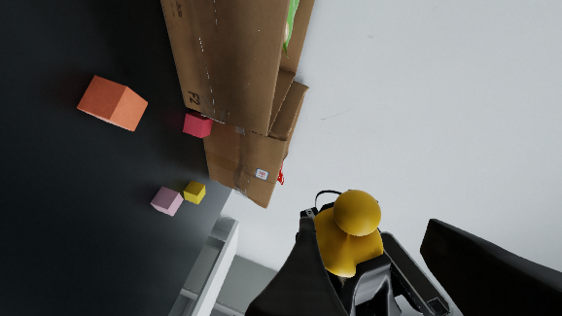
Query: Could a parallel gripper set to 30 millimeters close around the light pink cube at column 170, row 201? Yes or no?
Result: no
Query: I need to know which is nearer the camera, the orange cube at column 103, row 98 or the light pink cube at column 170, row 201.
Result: the orange cube
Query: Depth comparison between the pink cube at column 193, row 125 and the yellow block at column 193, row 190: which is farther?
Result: the yellow block
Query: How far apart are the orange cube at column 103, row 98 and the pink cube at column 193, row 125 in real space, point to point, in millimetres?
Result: 187 millimeters
